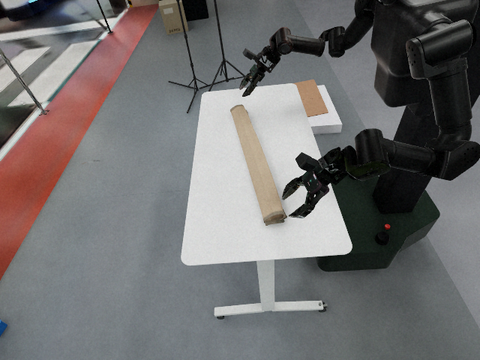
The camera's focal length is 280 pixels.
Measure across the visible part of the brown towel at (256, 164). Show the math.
Actual size: about 8.8 cm
Edges: (248, 168), (266, 161)
Size in the image = sqrt((266 - 248)^2 + (168 - 161)^2) = 19 px
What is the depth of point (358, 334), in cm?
145.2
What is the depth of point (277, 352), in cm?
143.9
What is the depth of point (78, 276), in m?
1.87
